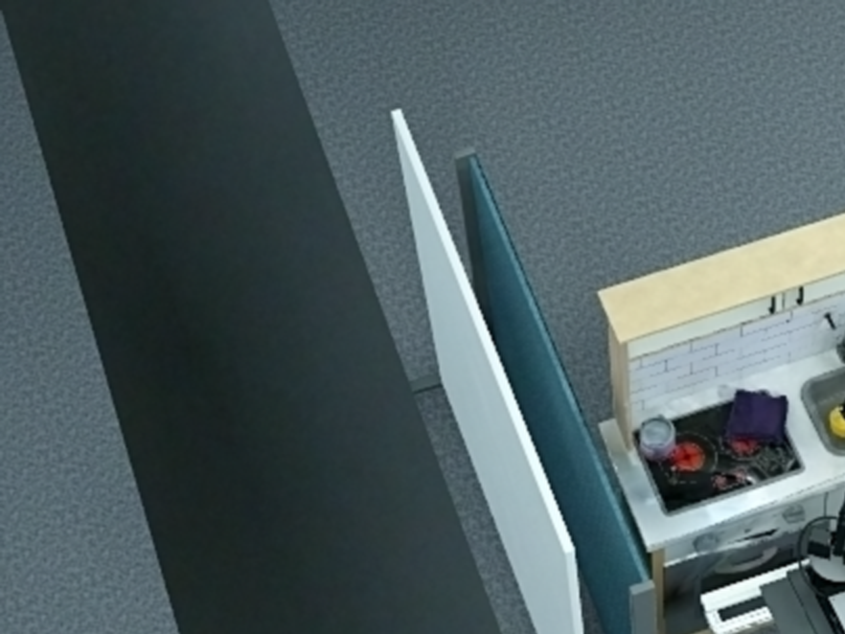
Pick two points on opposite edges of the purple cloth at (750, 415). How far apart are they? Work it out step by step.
Actual span ~ 10.4 cm
Edges: (730, 413), (786, 421)
Span in the image = sqrt((786 - 730)**2 + (421 - 413)**2) = 57 px
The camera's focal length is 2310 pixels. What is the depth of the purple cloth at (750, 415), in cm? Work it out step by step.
Distance from the camera = focal length * actual span / span in the image = 2310 * 10.4 / 57 = 421.5 cm
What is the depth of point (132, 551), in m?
4.856
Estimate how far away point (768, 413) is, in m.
4.254
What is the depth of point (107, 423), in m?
5.024
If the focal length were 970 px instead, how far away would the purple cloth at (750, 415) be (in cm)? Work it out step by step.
Distance from the camera = focal length * actual span / span in the image = 970 * 10.4 / 57 = 177.0 cm
